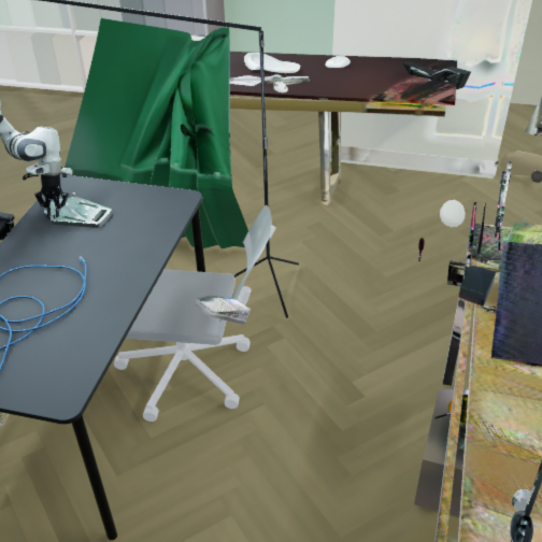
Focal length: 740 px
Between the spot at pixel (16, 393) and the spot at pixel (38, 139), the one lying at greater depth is the spot at pixel (38, 139).
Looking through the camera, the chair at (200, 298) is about 9.0 feet away.
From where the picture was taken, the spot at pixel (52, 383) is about 7.7 feet away.
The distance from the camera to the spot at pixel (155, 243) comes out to 9.6 feet.
